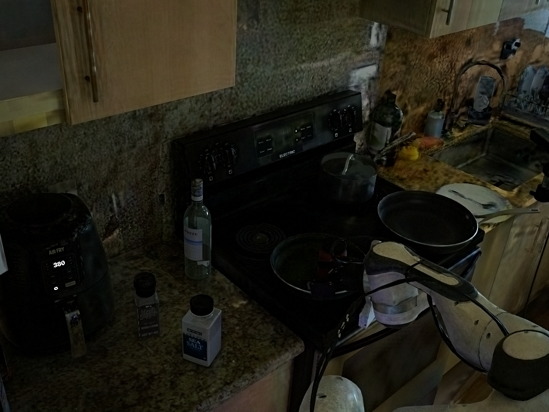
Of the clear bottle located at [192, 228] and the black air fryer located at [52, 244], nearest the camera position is the black air fryer.
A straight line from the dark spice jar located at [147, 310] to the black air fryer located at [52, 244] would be 0.3 meters long.
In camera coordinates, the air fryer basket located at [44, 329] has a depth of 1.4 meters.
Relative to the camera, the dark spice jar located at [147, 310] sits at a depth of 1.4 meters.
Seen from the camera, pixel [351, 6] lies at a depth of 2.0 meters.
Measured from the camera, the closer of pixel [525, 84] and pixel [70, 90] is pixel [70, 90].
